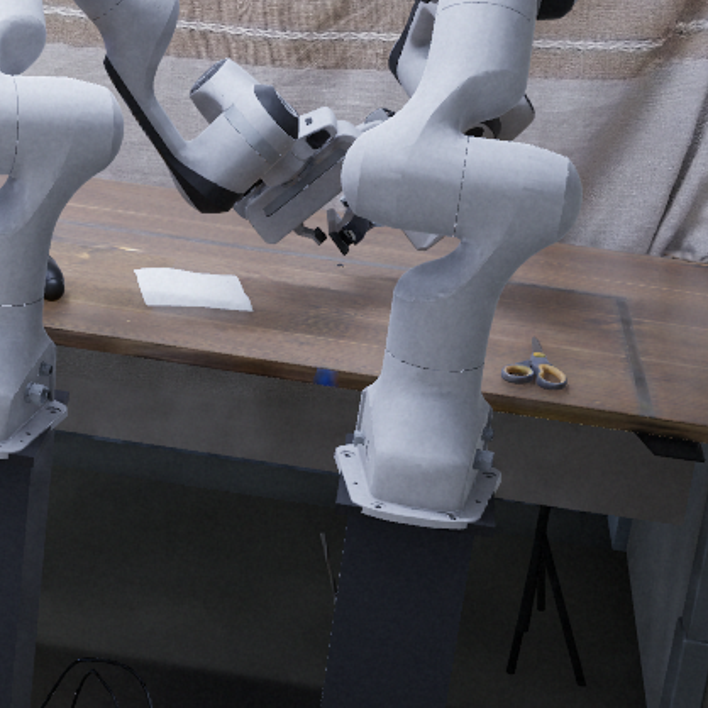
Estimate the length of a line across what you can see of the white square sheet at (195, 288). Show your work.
Physical size ≈ 14.7 cm
Edges: (139, 285), (243, 291)
Apparent size = √((243 - 139)² + (291 - 285)²) = 104 px
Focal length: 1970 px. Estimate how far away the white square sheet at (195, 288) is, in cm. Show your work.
Depth = focal length × physical size / apparent size = 1970 × 14.7 / 104 = 278.5 cm
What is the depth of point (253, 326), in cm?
264.6
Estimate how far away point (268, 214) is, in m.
2.72
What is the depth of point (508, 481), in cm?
332.6
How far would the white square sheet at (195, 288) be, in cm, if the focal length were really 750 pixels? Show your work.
Depth = focal length × physical size / apparent size = 750 × 14.7 / 104 = 106.0 cm
